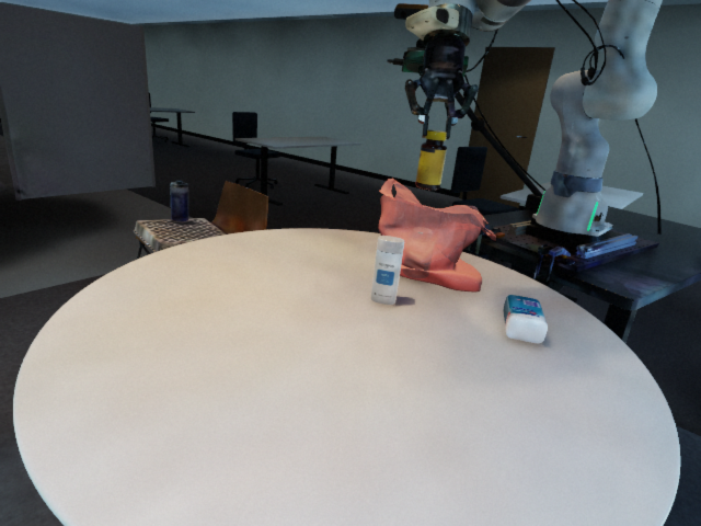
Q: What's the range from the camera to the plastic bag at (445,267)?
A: Approximately 86.3 centimetres.
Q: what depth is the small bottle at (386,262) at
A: Approximately 74.9 centimetres.
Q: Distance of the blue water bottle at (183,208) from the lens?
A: Approximately 197.7 centimetres.
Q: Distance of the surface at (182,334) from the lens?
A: Approximately 63.7 centimetres.
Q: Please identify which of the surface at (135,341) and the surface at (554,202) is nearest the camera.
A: The surface at (135,341).
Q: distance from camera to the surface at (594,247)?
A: Approximately 110.1 centimetres.
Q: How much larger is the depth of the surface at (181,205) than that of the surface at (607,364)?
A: Approximately 129.8 centimetres.
